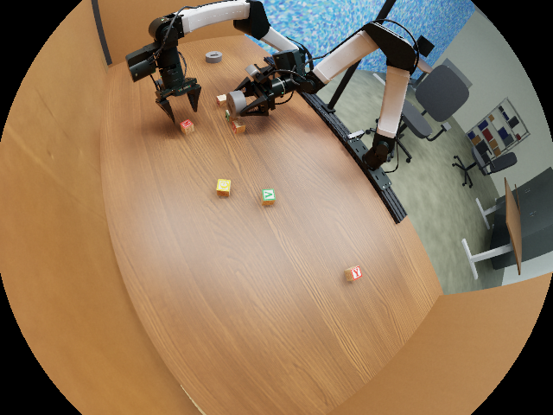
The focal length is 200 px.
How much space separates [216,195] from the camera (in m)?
0.457

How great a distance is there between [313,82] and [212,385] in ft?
2.501

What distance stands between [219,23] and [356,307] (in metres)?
1.405

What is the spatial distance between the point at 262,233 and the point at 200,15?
1.759 feet

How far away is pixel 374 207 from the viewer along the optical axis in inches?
21.74

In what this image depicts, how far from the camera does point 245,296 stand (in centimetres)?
38.7

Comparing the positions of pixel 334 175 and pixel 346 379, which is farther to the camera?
pixel 334 175

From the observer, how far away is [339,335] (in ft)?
1.281

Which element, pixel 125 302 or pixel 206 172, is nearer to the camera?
pixel 125 302

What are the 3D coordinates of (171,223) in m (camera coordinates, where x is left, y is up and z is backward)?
(0.243, -0.037, -0.408)

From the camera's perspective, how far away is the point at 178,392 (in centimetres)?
24.2

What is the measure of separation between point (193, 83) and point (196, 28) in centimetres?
15.4

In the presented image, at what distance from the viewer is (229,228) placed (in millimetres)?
436

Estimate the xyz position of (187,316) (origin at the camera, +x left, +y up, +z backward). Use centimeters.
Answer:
(19.0, -23.3, -34.2)

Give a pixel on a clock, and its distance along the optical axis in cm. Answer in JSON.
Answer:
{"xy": [237, 101], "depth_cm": 44.5}

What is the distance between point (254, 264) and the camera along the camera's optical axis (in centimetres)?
41.9

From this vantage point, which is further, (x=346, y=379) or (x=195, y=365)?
(x=346, y=379)

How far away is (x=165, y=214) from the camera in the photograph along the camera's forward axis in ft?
1.350
